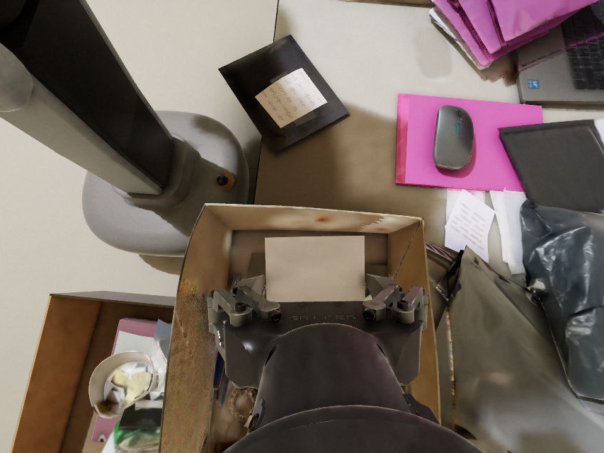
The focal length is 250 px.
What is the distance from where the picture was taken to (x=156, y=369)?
48.0 cm

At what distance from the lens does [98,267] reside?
1.08 meters

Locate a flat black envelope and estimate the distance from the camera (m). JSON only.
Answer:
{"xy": [294, 103], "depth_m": 0.383}

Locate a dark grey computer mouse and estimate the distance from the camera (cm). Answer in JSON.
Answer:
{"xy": [450, 152], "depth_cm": 34.6}

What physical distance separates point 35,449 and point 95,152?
0.58m

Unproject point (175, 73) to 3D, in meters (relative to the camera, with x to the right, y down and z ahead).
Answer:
(-0.639, -0.781, 1.275)

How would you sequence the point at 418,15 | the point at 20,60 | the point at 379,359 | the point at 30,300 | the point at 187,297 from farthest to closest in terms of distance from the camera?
the point at 30,300 > the point at 418,15 > the point at 20,60 > the point at 187,297 > the point at 379,359

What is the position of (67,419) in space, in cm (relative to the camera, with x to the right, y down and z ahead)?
(-49.7, 41.1, 53.9)

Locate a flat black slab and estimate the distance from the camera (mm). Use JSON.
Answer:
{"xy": [594, 165], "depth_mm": 356}

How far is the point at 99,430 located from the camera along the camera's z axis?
0.50 metres

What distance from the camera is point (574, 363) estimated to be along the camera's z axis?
244 mm

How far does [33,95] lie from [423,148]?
0.57 meters

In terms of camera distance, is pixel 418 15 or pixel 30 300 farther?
pixel 30 300

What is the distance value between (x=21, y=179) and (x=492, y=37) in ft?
5.77

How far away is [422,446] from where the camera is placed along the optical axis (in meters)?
0.03

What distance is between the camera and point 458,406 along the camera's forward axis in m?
0.26

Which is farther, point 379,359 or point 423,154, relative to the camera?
point 423,154

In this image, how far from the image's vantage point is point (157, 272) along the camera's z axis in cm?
107.1

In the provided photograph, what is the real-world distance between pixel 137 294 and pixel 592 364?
747mm

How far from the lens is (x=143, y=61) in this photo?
128.9 centimetres

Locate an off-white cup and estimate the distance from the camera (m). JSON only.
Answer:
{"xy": [106, 391], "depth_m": 0.469}

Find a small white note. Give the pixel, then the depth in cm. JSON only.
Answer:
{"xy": [473, 221], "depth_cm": 35.2}
